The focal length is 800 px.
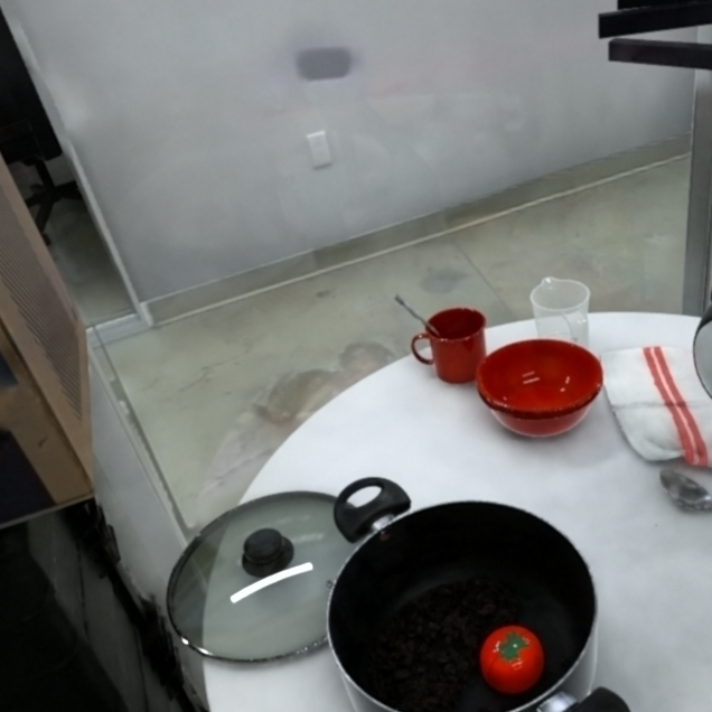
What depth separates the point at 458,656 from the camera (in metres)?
0.757

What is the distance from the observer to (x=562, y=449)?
0.985 meters

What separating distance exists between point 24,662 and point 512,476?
57.1 cm

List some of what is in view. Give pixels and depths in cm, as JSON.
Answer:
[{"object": "red mug", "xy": [470, 339], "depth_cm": 109.4}, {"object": "black pot", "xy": [564, 591], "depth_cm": 77.7}, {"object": "toy tomato", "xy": [524, 662], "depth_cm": 70.2}, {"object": "small spoon", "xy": [692, 499], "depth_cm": 87.0}]

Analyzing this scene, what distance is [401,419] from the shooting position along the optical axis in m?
1.099

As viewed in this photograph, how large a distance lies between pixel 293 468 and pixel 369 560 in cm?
28.7

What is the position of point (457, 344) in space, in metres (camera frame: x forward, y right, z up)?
(1.093, 0.141, 0.015)

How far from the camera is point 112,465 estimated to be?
3.990ft

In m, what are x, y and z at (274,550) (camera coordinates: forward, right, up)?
(0.867, -0.088, -0.213)

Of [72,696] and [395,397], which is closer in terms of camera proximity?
[72,696]

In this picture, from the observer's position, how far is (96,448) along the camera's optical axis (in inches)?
47.00

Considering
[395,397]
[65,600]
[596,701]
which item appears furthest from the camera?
[395,397]

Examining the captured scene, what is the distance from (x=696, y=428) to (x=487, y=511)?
33.3 centimetres

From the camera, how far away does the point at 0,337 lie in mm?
668

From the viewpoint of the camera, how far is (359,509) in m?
0.813

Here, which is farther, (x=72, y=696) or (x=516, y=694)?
(x=72, y=696)

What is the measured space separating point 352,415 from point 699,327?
1.980 feet

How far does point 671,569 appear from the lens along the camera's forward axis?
803mm
